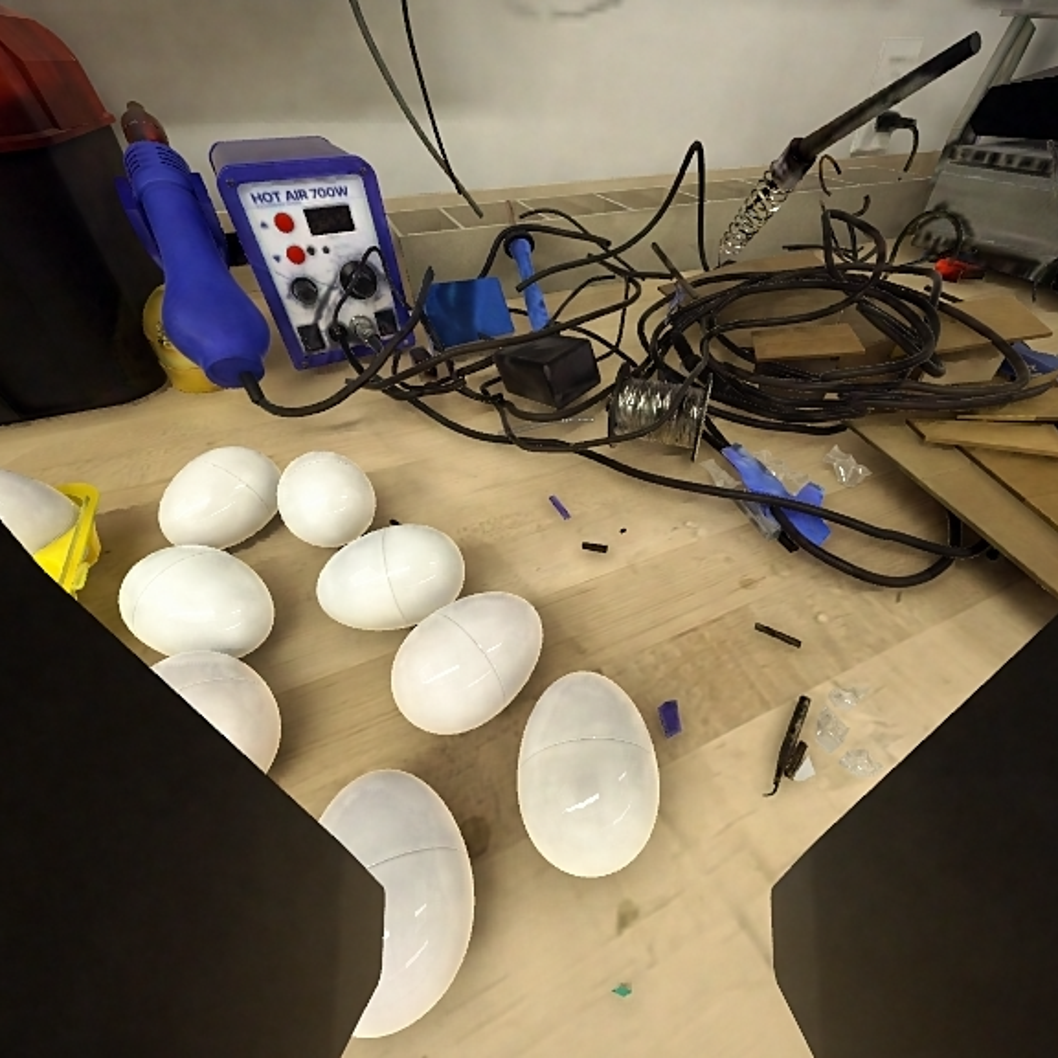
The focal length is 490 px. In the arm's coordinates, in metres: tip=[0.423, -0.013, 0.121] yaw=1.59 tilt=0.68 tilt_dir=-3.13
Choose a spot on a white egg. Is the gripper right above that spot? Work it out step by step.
White egg: at (223, 610)
Going straight down, the gripper lands at: (579, 981)
Error right in the picture ≈ -0.138 m
Error up in the picture ≈ 0.105 m
Picture right, in the arm's axes = (cos(yaw), sin(yaw)) = (cos(1.59), sin(1.59)) = (-0.019, 1.000)
Picture up, in the arm's axes = (-sin(yaw), cos(yaw)) = (-1.000, -0.019)
Move = error right × picture right + error up × picture up = -0.138 × (-0.019, 1.000) + 0.105 × (-1.000, -0.019) = (-0.102, -0.140) m
Goal = tip + move = (0.423, -0.013) + (-0.102, -0.140) = (0.321, -0.153) m
Distance to move = √((-0.102)² + (-0.140)²) = 0.173 m
Lined up (within 0.02 m)? 0.173 ≥ 0.02, so no
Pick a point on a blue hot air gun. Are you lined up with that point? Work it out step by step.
Blue hot air gun: at (215, 311)
Going straight down, the gripper lands at: (579, 981)
Error right in the picture ≈ -0.223 m
Error up in the picture ≈ 0.300 m
Picture right, in the arm's axes = (cos(yaw), sin(yaw)) = (cos(1.59), sin(1.59)) = (-0.019, 1.000)
Picture up, in the arm's axes = (-sin(yaw), cos(yaw)) = (-1.000, -0.019)
Move = error right × picture right + error up × picture up = -0.223 × (-0.019, 1.000) + 0.300 × (-1.000, -0.019) = (-0.296, -0.229) m
Goal = tip + move = (0.423, -0.013) + (-0.296, -0.229) = (0.127, -0.242) m
Distance to move = √((-0.296)² + (-0.229)²) = 0.374 m
Lined up (within 0.02 m)? 0.374 ≥ 0.02, so no
